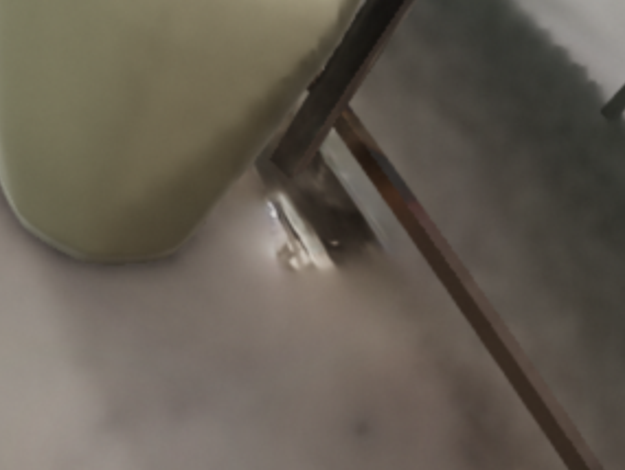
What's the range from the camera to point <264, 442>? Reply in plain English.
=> The depth is 70.7 cm.
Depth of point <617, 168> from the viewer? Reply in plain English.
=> Maybe 151.2 cm.
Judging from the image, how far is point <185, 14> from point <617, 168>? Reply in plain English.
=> I'd say 131.1 cm.
